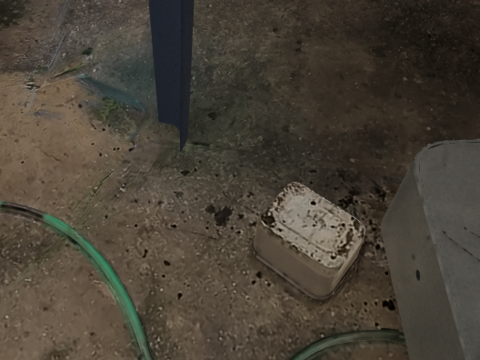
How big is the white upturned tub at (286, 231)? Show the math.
Actual size ~ 17.1 cm
Edge pixels: (266, 209), (350, 269)
Size in the image = sqrt((350 - 266)**2 + (269 - 209)**2) = 103 px
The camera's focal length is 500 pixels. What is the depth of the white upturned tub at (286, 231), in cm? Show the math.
Depth = focal length * actual size / size in the image = 500 * 17.1 / 103 = 83.0 cm
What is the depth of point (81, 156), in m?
1.010
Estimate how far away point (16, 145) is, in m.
1.034
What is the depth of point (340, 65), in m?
1.084
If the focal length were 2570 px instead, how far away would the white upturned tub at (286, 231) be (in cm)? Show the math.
Depth = focal length * actual size / size in the image = 2570 * 17.1 / 103 = 426.7 cm
